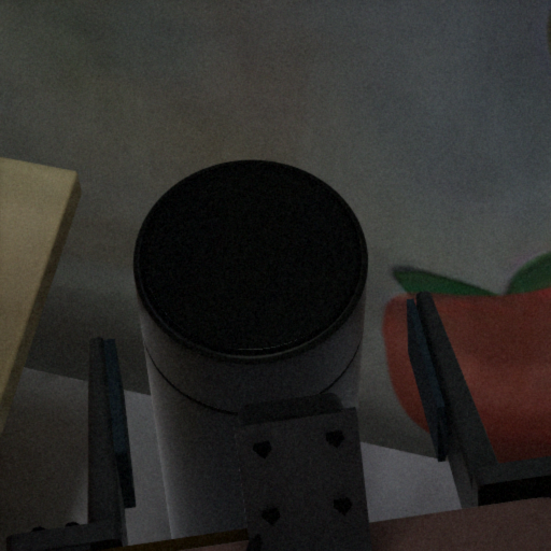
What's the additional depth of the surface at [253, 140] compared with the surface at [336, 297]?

Approximately 129 mm.

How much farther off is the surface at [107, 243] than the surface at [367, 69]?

It's 139 mm deeper.

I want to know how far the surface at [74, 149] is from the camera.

Close to 670 mm.

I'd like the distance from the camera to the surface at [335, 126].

It's roughly 616 mm from the lens.

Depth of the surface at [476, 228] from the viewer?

About 630 mm from the camera.

